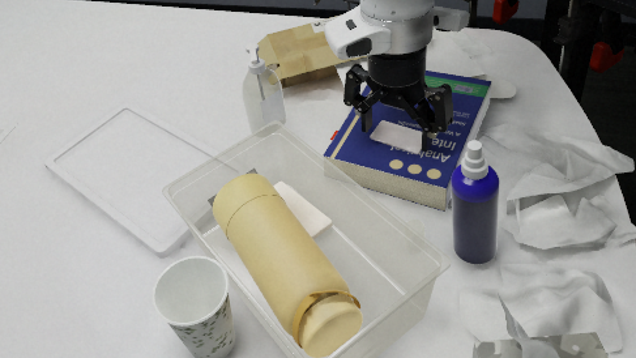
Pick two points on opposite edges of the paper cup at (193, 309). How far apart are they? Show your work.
True size ≈ 8.3 cm
Edges: (157, 314), (231, 305)
Apparent size = √((231 − 157)² + (314 − 305)²) = 75 px
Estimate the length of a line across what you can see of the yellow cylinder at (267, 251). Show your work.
True size ≈ 8.6 cm
Edges: (246, 268), (302, 226)
Apparent size = √((302 − 246)² + (268 − 226)²) = 70 px
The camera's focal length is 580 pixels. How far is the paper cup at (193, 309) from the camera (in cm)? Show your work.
Distance = focal length × true size ÷ apparent size = 580 × 8.3 ÷ 75 = 64.2 cm
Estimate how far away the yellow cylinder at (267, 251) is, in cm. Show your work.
Distance = focal length × true size ÷ apparent size = 580 × 8.6 ÷ 70 = 71.3 cm
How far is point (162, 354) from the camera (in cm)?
71.6
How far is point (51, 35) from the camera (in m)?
1.387
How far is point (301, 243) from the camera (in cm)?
69.6
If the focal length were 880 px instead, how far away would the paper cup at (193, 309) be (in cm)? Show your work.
Distance = focal length × true size ÷ apparent size = 880 × 8.3 ÷ 75 = 97.4 cm
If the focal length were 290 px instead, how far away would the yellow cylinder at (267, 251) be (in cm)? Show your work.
Distance = focal length × true size ÷ apparent size = 290 × 8.6 ÷ 70 = 35.6 cm
